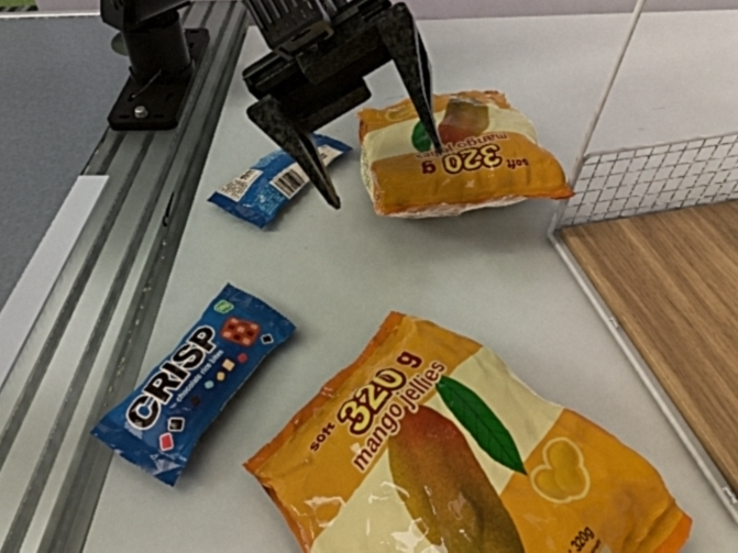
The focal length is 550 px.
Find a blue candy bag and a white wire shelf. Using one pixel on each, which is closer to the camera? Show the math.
Blue candy bag: at (172, 405), depth: about 32.6 cm
White wire shelf: at (583, 280), depth: about 39.7 cm
Comparison: 32.6 < 39.7
Answer: blue candy bag
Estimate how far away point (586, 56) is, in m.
0.632
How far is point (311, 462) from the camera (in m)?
0.275
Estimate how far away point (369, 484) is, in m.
0.256
